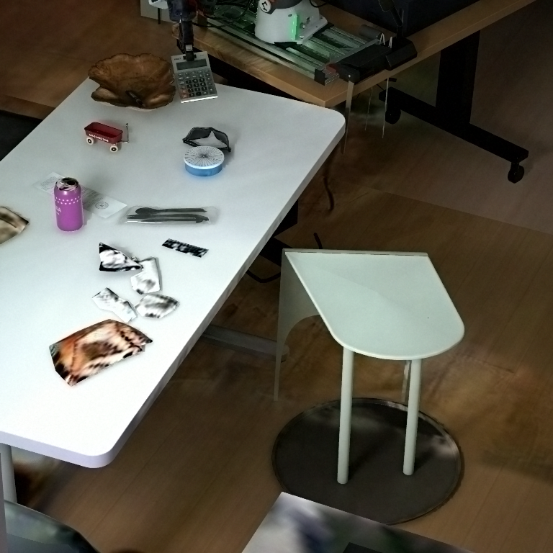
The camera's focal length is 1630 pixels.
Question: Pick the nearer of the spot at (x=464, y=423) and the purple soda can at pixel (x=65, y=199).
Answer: purple soda can at pixel (x=65, y=199)

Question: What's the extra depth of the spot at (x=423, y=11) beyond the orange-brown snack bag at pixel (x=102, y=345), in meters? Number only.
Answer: 1.23

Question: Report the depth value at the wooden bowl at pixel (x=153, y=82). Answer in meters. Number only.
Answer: 4.54

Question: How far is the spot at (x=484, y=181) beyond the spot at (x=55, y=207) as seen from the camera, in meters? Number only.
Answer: 1.62

